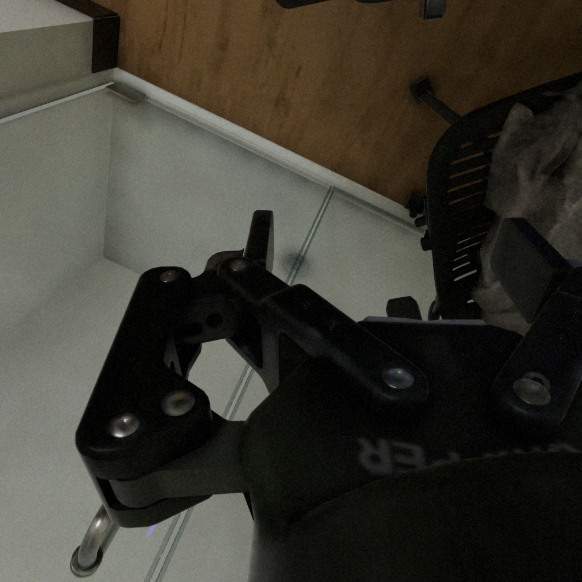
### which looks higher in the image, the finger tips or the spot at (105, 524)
the finger tips

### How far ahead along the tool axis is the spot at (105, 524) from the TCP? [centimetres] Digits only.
4.4

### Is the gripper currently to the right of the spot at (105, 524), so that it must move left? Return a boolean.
true

